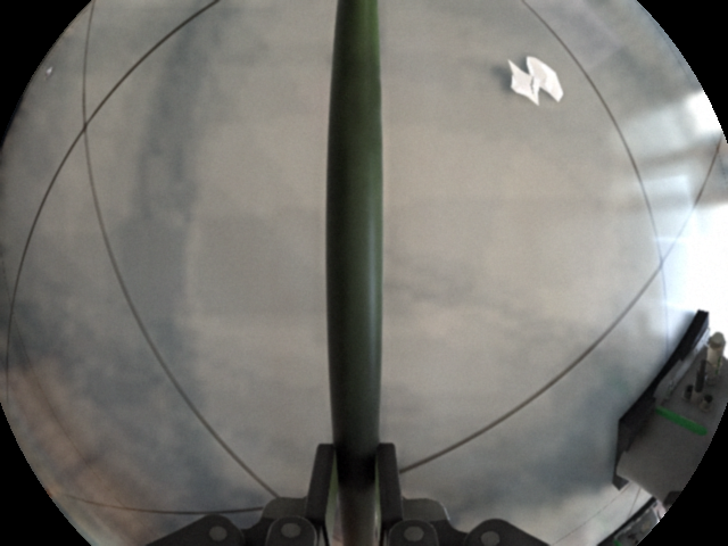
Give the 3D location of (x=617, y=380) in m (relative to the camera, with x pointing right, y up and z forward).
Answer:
(0.227, -0.096, 0.147)

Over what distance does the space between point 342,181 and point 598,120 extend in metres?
0.22

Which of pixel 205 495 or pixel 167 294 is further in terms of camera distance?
pixel 205 495

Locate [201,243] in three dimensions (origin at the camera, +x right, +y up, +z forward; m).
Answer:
(-0.097, 0.017, 0.138)

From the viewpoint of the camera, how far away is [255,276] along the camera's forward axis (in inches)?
5.51

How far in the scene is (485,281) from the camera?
139 millimetres

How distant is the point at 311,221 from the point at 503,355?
0.14 metres

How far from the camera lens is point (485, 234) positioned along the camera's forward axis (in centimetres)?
13.6

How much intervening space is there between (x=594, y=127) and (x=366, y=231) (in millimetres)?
206

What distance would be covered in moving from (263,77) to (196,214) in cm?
9.5

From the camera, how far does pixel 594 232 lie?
134 mm

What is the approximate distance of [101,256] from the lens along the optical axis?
5.52 inches

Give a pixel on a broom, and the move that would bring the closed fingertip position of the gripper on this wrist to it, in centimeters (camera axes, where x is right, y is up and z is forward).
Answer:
(363, 369), offset (0.3, 4.5, -1.2)

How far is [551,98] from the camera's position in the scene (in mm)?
125

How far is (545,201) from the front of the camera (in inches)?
5.24

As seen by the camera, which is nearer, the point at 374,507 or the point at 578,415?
the point at 374,507

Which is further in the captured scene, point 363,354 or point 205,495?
point 205,495

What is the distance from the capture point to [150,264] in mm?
140
